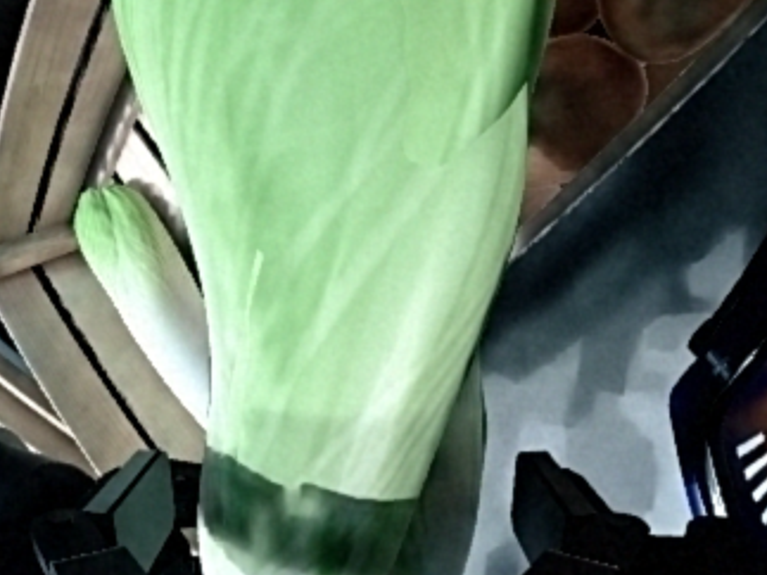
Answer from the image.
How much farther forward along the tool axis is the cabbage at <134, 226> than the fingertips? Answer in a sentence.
Projected onto the approach axis, the distance from the fingertips to the cabbage at <134, 226> comes to 39.1 centimetres.
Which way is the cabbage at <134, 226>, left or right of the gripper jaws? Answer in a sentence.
To reach the cabbage at <134, 226>, the hand has to go left.
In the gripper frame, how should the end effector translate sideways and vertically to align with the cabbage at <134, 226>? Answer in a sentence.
Aligning the claw with the cabbage at <134, 226> in the tool frame takes 20.2 centimetres to the left and 5.9 centimetres up.
